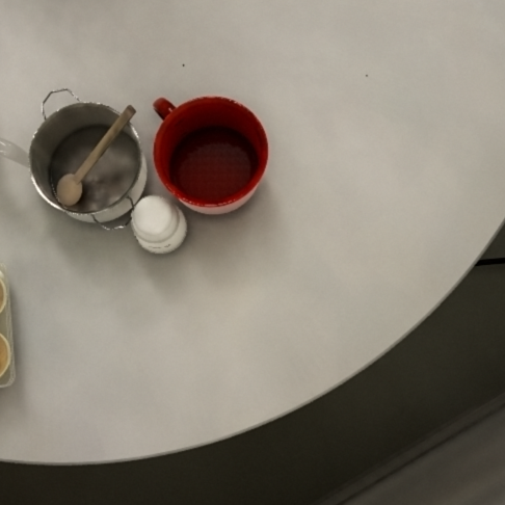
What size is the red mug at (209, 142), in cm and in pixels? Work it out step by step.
Physical size ≈ 10.3 cm
Edge pixels: (209, 96), (209, 214)
Size in the image = 214 − 96 = 118 px
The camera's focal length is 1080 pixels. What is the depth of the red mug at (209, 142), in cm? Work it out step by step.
Depth = focal length × physical size ÷ size in the image = 1080 × 10.3 ÷ 118 = 94.3 cm
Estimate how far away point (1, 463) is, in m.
1.68
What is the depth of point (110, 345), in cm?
92.6
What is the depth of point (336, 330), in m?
0.90
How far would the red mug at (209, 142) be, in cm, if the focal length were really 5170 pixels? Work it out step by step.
Depth = focal length × physical size ÷ size in the image = 5170 × 10.3 ÷ 118 = 451.3 cm
